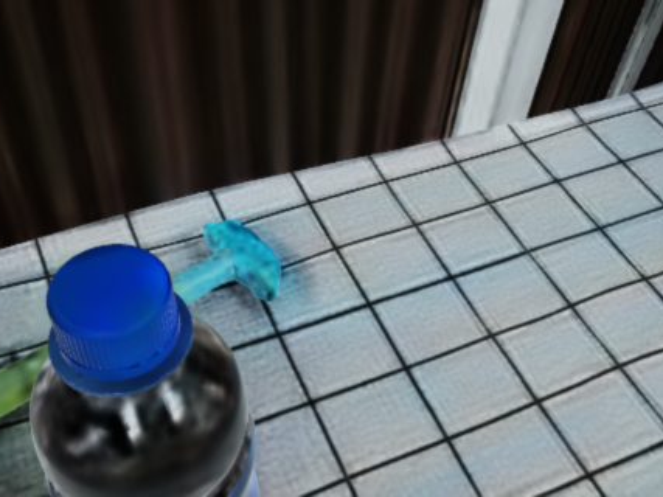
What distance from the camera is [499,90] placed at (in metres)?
0.498

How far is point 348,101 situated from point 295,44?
6.3 centimetres

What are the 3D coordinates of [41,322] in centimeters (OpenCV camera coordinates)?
(-13.5, 3.4, 34.5)

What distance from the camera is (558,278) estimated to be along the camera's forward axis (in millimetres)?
379

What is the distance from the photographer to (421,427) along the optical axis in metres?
0.319

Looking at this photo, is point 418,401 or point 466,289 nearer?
point 418,401

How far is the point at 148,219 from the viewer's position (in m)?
0.392

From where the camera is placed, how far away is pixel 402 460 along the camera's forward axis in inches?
12.17

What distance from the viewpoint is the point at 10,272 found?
14.32 inches

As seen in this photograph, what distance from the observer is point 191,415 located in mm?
173

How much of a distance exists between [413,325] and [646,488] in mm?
119

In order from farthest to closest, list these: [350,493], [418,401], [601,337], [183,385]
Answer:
[601,337] → [418,401] → [350,493] → [183,385]

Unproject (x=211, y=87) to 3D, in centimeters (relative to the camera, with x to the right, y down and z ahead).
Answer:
(-6.6, -8.9, 41.3)

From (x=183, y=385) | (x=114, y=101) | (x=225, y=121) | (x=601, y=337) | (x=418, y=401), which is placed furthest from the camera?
(x=225, y=121)

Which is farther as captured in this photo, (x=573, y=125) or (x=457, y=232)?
(x=573, y=125)

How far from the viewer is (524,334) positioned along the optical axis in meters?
0.355

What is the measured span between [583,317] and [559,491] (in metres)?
0.093

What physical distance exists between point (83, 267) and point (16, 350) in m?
0.202

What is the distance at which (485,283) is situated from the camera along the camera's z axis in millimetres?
375

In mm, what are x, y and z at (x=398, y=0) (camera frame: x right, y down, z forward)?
(38, -141, 425)

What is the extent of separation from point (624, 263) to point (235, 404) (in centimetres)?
27.1

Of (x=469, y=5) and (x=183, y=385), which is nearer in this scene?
(x=183, y=385)

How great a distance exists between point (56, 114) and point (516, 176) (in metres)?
0.254
